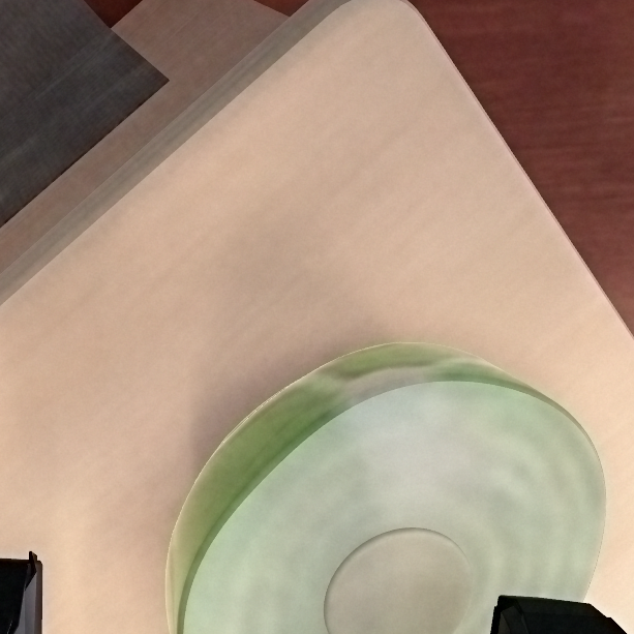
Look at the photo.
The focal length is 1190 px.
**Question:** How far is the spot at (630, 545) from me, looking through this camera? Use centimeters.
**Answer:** 20.0 centimeters.

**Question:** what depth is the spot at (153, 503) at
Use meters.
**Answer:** Maybe 0.167 meters.

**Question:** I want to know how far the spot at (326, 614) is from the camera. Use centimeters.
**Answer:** About 14.1 centimeters from the camera.

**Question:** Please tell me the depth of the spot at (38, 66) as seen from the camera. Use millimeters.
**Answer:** That's 238 millimeters.

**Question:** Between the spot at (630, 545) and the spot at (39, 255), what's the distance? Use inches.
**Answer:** Around 4.3 inches, point to point.

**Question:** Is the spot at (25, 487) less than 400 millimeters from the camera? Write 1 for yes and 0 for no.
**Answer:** 1

